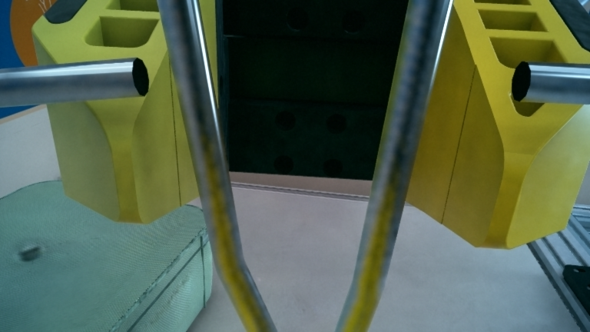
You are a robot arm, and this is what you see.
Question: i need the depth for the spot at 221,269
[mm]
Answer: ~65 mm

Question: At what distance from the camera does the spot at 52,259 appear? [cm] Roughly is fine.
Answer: ~34 cm

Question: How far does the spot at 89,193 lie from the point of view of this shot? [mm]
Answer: ~69 mm

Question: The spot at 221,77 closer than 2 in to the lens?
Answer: no

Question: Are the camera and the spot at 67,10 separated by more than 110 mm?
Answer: no

